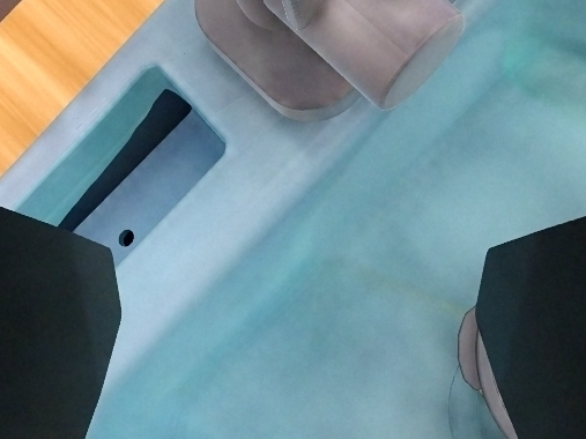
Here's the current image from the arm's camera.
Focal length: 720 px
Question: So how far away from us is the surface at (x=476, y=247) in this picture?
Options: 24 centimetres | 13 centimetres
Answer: 24 centimetres

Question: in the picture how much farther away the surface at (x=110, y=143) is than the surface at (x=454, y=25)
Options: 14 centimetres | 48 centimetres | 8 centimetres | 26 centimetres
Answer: 8 centimetres

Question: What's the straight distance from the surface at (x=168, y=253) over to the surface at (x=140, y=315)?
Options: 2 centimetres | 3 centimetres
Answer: 2 centimetres

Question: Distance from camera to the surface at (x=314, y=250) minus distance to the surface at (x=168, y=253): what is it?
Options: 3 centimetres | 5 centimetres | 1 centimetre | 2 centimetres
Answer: 3 centimetres

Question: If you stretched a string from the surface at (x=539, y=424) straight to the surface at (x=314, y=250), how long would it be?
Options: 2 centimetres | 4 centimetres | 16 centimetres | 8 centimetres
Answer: 16 centimetres

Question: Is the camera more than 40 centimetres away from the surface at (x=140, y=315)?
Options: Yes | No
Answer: No

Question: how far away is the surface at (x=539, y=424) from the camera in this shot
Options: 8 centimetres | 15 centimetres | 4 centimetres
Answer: 8 centimetres

